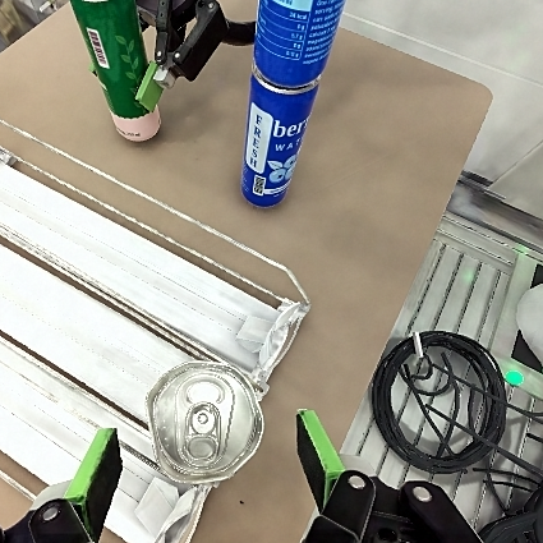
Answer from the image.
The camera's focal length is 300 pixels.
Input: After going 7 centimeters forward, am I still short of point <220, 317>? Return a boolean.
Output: True
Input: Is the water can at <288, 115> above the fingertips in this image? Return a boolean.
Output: True
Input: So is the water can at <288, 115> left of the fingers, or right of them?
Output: Right
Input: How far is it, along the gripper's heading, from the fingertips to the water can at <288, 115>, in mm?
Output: Roughly 123 millimeters
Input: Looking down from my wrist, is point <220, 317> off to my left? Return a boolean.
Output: False
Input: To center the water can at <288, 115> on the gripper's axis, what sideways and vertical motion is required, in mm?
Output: Right: 63 millimeters, up: 173 millimeters
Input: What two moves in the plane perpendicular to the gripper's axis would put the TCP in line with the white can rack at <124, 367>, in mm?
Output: Left: 74 millimeters, down: 27 millimeters
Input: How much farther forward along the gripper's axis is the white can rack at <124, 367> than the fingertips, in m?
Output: Roughly 0.112 meters
